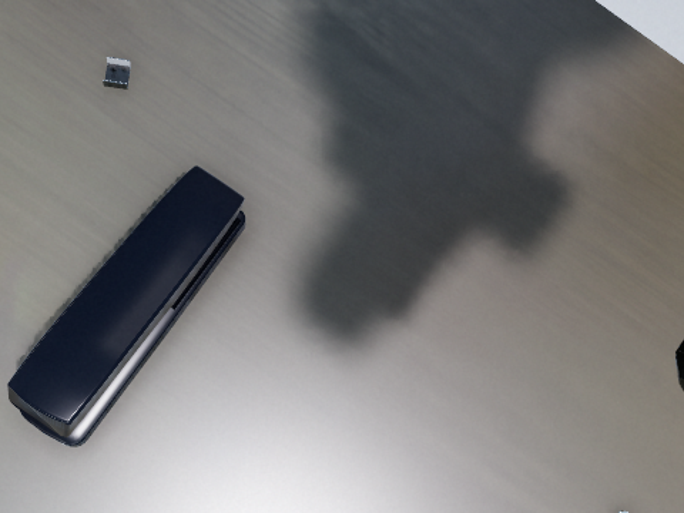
I need the actual distance from the small u-shaped channel @ column 118, row 67 to point column 241, row 116, not the on-screen one. [centimeters] -> 5.9
What's the depth to point column 34, row 456, in centimeters? -> 29.9
Tell me: point column 167, row 280 or point column 241, row 116, which is nearer the camera? -> point column 167, row 280
